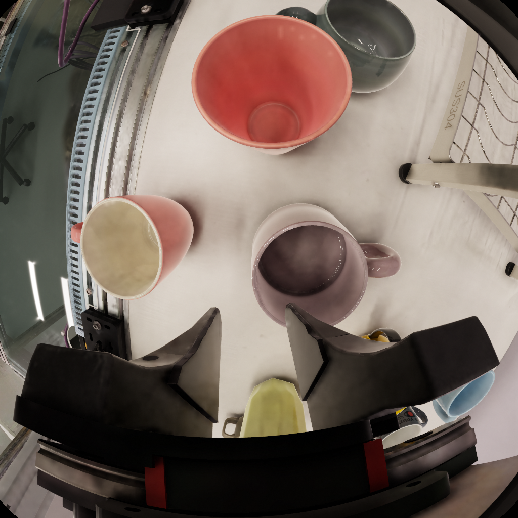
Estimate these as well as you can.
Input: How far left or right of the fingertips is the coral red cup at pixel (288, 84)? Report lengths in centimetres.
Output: Roughly 4.0 cm right.
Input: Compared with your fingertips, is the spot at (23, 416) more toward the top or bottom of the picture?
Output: The spot at (23, 416) is nearer the bottom of the picture than the fingertips.
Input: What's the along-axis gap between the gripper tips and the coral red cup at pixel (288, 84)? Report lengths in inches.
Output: About 5.7 in, forward only.
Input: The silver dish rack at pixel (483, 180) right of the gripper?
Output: yes
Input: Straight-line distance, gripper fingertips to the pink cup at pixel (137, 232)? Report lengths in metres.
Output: Estimated at 0.177 m.
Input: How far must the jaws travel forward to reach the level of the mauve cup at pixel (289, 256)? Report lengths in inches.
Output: Around 3.9 in forward.
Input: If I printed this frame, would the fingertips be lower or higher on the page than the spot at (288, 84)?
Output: The fingertips are lower in the frame.
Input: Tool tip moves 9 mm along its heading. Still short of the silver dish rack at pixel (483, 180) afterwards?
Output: yes
